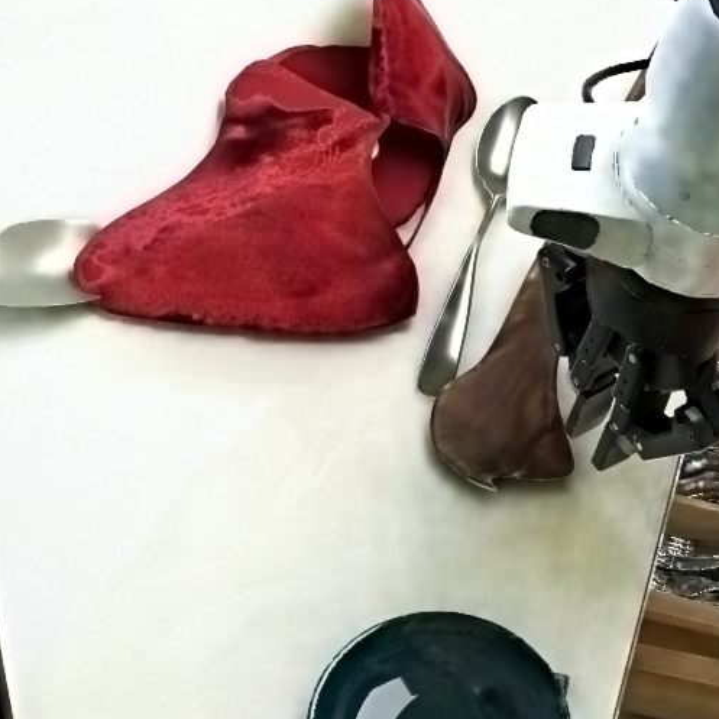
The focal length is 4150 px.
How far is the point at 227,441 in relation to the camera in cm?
211.6

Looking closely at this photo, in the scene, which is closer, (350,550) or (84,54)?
(350,550)

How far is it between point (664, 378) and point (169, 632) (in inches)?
11.35

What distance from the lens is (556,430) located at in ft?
6.921

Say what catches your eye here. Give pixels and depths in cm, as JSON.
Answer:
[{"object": "silver serving spoon", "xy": [18, 253], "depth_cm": 215.0}, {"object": "red cloth", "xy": [252, 252], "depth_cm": 213.7}, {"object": "brown wooden spatula", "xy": [521, 430], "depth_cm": 211.4}]

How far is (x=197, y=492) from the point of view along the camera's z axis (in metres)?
2.102

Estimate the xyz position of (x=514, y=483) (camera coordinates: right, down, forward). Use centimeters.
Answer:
(7.9, 6.3, 210.5)

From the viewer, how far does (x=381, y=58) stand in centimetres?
216.1

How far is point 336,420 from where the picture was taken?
212.2 centimetres

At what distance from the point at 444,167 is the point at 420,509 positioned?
0.202 metres

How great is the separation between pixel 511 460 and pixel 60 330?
24.5 cm

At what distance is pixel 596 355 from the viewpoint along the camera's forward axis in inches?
78.54

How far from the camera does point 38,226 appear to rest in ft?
7.078

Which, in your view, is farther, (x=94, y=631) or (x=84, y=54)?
(x=84, y=54)

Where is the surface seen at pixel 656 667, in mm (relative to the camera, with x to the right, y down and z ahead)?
(158, 164, 2209)

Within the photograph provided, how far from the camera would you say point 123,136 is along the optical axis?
2.201 metres

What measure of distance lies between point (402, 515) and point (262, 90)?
0.823 ft
